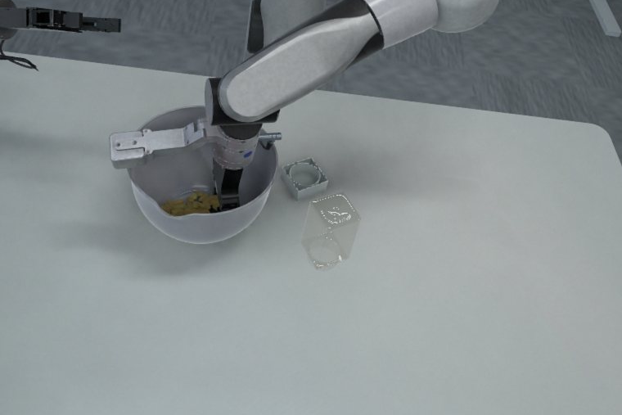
How far should the jaws open to grab the white lid?
64 mm.
